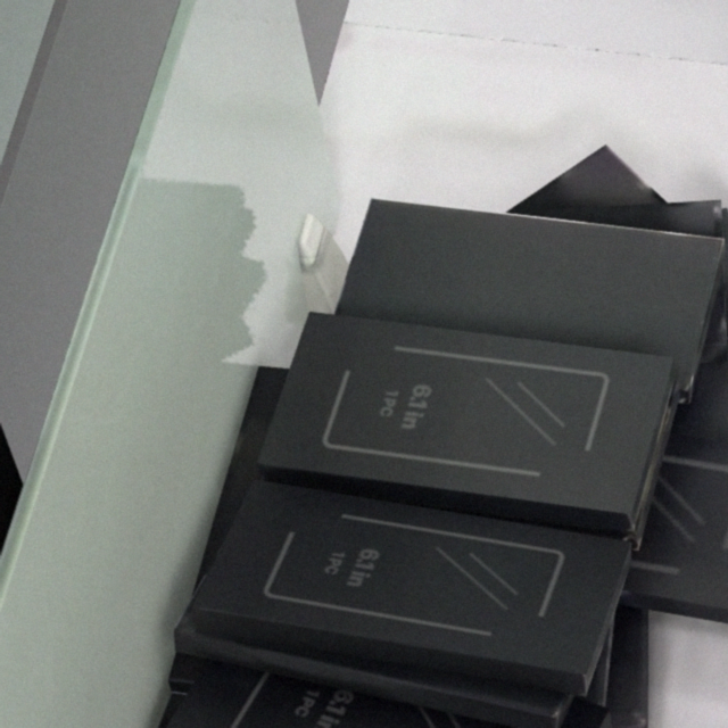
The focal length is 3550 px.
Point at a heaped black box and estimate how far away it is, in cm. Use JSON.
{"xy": [402, 579], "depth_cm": 163.1}
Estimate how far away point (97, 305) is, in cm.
149.5
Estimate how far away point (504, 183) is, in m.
1.901
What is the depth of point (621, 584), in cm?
164.4
